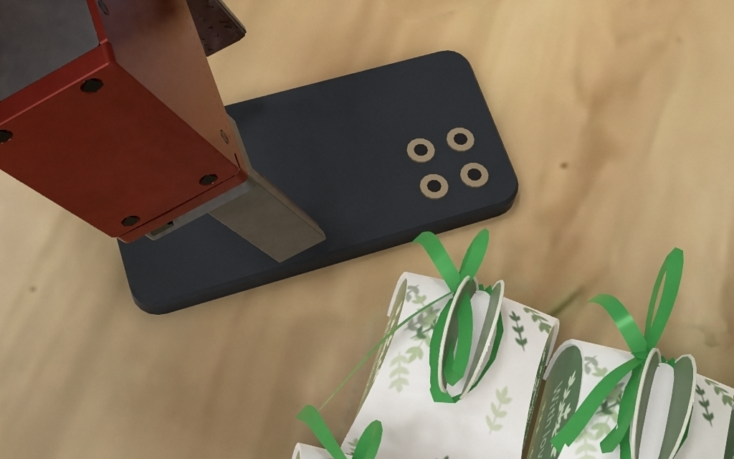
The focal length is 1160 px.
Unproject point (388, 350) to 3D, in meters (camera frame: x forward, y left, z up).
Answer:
(0.410, -0.008, -0.043)

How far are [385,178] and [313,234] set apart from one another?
0.267 feet

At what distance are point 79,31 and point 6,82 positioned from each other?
0.022 meters

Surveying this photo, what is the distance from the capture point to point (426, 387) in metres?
0.400

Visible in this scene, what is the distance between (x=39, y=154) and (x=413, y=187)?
24.0 cm

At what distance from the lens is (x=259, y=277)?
0.477m

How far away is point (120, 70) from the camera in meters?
0.268

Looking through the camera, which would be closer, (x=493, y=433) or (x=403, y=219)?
(x=493, y=433)

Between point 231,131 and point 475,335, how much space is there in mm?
123

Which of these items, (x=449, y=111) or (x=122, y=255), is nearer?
(x=122, y=255)

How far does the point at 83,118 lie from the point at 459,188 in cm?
25.0

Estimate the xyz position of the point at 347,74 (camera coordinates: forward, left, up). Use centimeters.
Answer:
(52.9, 0.9, 7.1)

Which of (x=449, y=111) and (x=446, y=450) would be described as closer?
(x=446, y=450)

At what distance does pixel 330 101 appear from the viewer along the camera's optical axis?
522 mm

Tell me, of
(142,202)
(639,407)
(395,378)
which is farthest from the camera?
(395,378)

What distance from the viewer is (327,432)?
15.06 inches

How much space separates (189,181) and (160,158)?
16 mm

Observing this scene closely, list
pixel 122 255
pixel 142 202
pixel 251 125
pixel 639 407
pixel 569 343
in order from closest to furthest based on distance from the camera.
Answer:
pixel 142 202, pixel 639 407, pixel 569 343, pixel 122 255, pixel 251 125

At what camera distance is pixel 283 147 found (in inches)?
19.99

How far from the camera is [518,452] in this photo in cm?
40.6

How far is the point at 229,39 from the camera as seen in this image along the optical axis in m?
0.481

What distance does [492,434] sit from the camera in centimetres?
40.3

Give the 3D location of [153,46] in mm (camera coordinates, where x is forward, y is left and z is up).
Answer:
(300, 55, 48)
